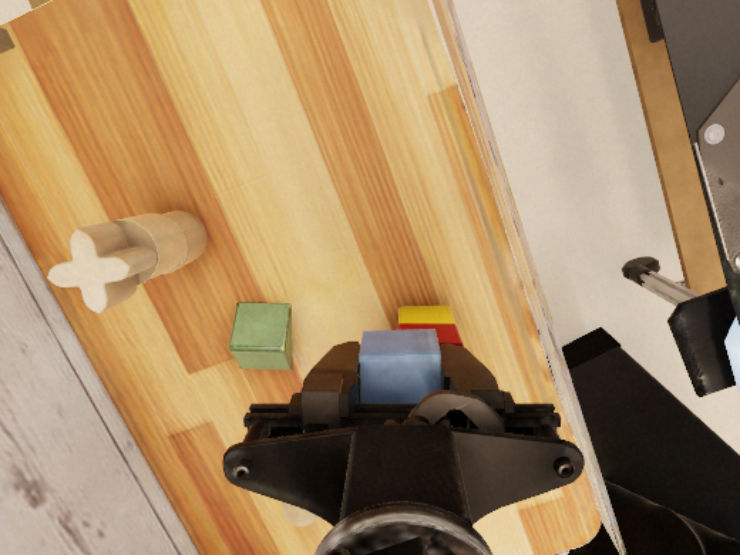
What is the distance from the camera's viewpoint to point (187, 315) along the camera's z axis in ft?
0.985

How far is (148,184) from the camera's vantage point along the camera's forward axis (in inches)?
11.14

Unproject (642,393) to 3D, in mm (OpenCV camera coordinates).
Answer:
(347, 148, 650)

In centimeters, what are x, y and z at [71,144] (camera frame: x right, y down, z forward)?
(-15.4, -6.9, 28.0)

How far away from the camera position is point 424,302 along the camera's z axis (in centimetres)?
29.2

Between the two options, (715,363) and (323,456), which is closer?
(323,456)

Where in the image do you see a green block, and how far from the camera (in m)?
(263, 346), 0.281 m

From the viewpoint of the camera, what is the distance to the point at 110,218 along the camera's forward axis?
0.947ft

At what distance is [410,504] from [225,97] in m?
0.230

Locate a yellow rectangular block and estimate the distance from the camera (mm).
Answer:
(409, 316), 275 mm

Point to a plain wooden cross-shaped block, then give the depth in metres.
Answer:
(111, 275), 0.206 metres

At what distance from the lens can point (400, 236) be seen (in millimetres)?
283

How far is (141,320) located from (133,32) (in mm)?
151

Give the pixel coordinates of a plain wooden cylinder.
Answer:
[158, 229]

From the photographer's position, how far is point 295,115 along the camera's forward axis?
0.270 meters

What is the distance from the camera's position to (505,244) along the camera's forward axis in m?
0.281

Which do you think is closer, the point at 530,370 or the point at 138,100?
the point at 138,100

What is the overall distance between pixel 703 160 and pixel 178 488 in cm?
34.5

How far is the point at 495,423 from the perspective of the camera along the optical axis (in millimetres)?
154

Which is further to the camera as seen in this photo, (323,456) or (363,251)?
(363,251)

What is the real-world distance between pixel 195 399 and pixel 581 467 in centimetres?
23.4
